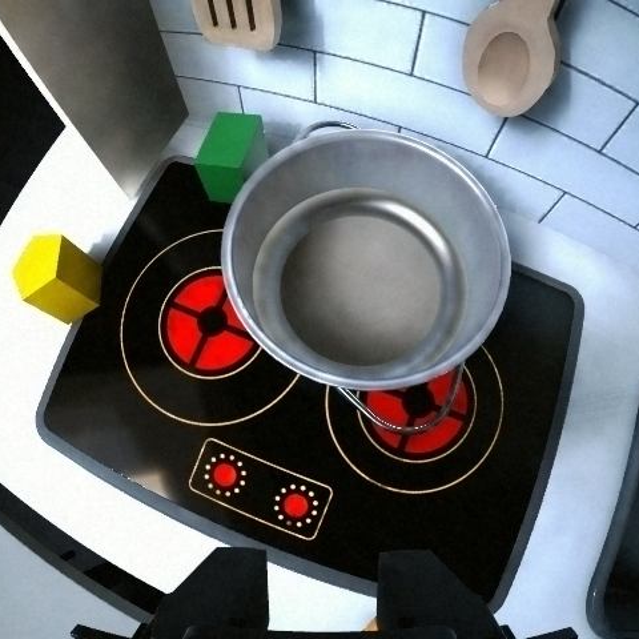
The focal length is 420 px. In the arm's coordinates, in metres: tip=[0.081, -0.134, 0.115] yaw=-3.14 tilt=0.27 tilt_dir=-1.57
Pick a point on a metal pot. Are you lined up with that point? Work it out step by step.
Metal pot: at (412, 264)
Spot straight below the gripper: (325, 519)
Offset right in the picture ≈ 0.046 m
Offset up in the picture ≈ 0.130 m
Picture right, in the arm's axes = (cos(yaw), sin(yaw)) = (cos(-3.14), sin(-3.14)) = (-1.000, -0.002)
Picture up, in the arm's axes = (-sin(yaw), cos(yaw)) = (0.002, -1.000)
Move = offset right · picture right + offset up · picture up = 0.046 · (-1.000, -0.002) + 0.130 · (0.002, -1.000) = (-0.046, -0.130) m
Goal = tip + move = (0.081, -0.134) + (-0.046, -0.130) = (0.035, -0.264) m
Length of the move = √((-0.046)² + (-0.130)²) = 0.138 m
Lined up (within 0.02 m)? 0.138 ≥ 0.02, so no
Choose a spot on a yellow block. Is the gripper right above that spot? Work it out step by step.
Yellow block: at (51, 288)
Spot straight below the gripper: (325, 519)
Offset right in the picture ≈ -0.139 m
Offset up in the picture ≈ 0.105 m
Picture right, in the arm's axes = (cos(yaw), sin(yaw)) = (cos(-3.14), sin(-3.14)) = (-1.000, -0.002)
Picture up, in the arm's axes = (-sin(yaw), cos(yaw)) = (0.002, -1.000)
Move = offset right · picture right + offset up · picture up = -0.139 · (-1.000, -0.002) + 0.105 · (0.002, -1.000) = (0.139, -0.105) m
Goal = tip + move = (0.081, -0.134) + (0.139, -0.105) = (0.220, -0.239) m
Length of the move = √(0.139² + (-0.105)²) = 0.174 m
Lined up (within 0.02 m)? 0.174 ≥ 0.02, so no
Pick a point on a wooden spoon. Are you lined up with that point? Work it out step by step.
Wooden spoon: at (491, 68)
Spot straight below the gripper: (325, 519)
Offset right in the picture ≈ 0.065 m
Offset up in the picture ≈ 0.170 m
Picture right, in the arm's axes = (cos(yaw), sin(yaw)) = (cos(-3.14), sin(-3.14)) = (-1.000, -0.002)
Picture up, in the arm's axes = (-sin(yaw), cos(yaw)) = (0.002, -1.000)
Move = offset right · picture right + offset up · picture up = 0.065 · (-1.000, -0.002) + 0.170 · (0.002, -1.000) = (-0.065, -0.170) m
Goal = tip + move = (0.081, -0.134) + (-0.065, -0.170) = (0.016, -0.304) m
Length of the move = √((-0.065)² + (-0.170)²) = 0.182 m
Lined up (within 0.02 m)? 0.182 ≥ 0.02, so no
